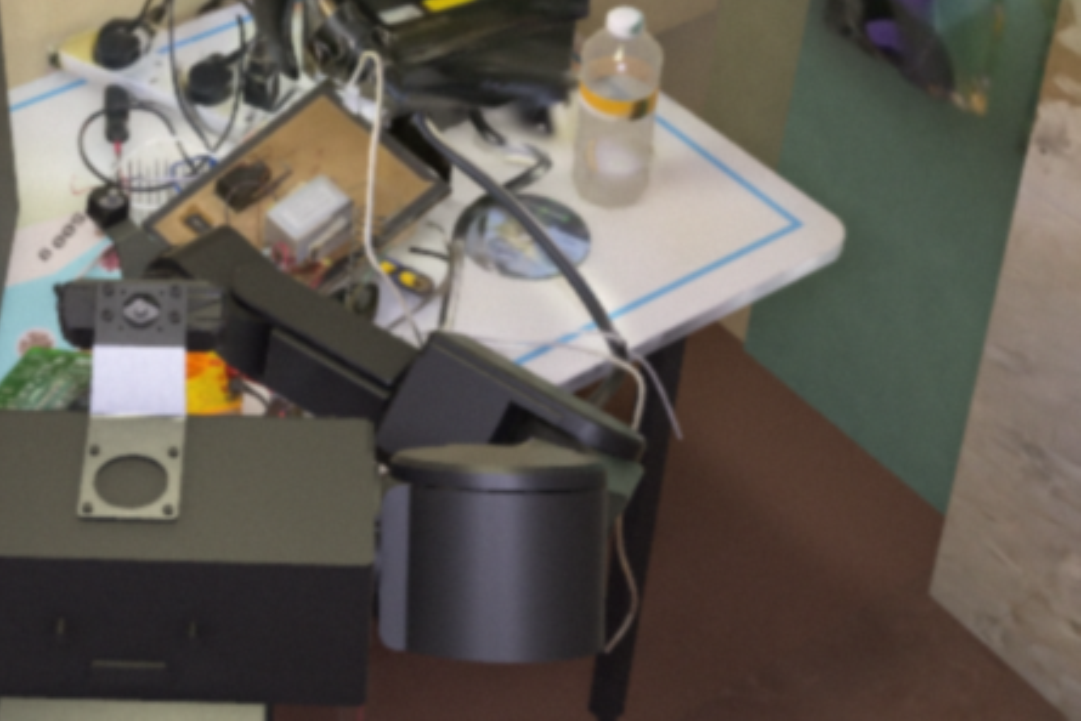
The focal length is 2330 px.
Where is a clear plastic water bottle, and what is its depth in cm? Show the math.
Position in the image: (615, 71)
Opposite edges: (578, 112), (655, 118)
Size in pixels = sqrt((655 - 578)**2 + (118 - 112)**2) = 77 px
Real size ~ 7.2 cm
Depth = focal length * real size / size in pixels = 2330 * 7.2 / 77 = 217.9 cm
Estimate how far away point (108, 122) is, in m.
2.308
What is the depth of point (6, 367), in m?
2.069
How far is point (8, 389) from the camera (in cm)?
202.5
